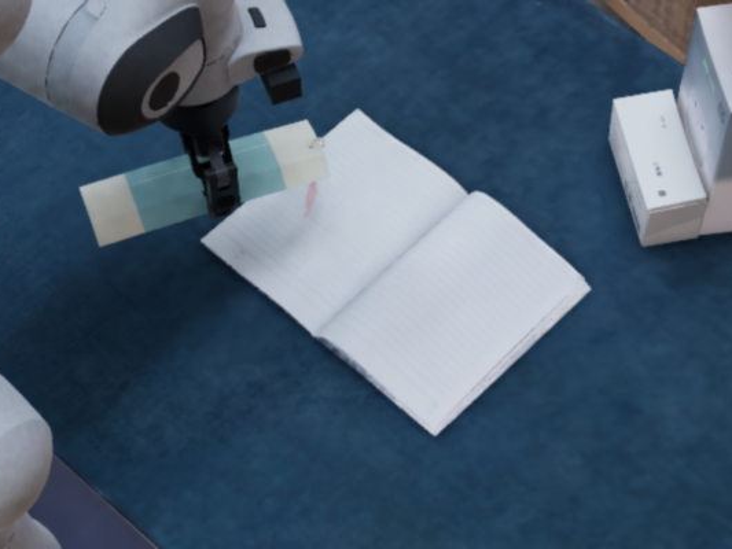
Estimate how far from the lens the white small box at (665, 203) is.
1.56 meters

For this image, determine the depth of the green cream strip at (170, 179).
1.51 meters

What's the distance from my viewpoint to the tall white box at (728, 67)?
1.48 meters

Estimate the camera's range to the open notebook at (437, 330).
1.55 meters

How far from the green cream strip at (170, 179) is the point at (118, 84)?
0.31 meters

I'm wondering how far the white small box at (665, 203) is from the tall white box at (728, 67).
0.14 meters

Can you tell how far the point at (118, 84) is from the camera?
1.21 meters

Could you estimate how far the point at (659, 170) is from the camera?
1.58 meters

